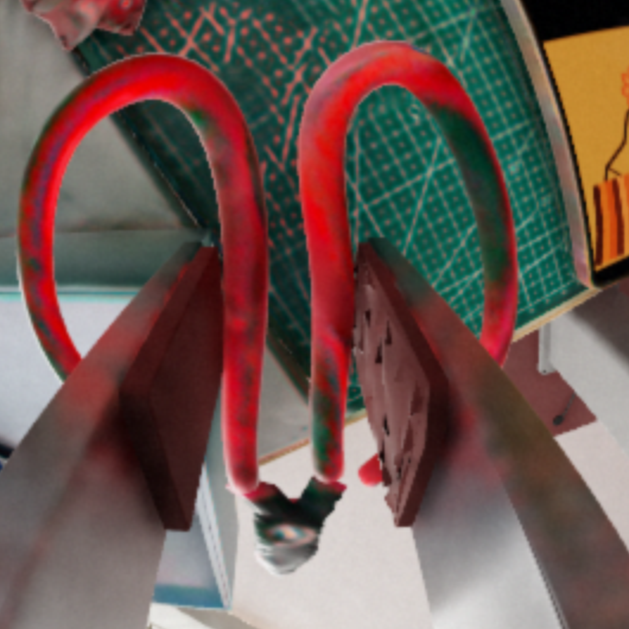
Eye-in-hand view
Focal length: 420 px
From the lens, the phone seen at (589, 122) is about 138 millimeters away.
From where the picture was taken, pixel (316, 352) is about 75 millimeters away.
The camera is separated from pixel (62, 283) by 106 millimeters.
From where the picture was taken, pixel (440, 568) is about 34 millimeters away.
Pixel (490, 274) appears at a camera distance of 71 millimeters.
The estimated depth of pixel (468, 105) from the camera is 57 millimeters.
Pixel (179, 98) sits 54 millimeters from the camera.
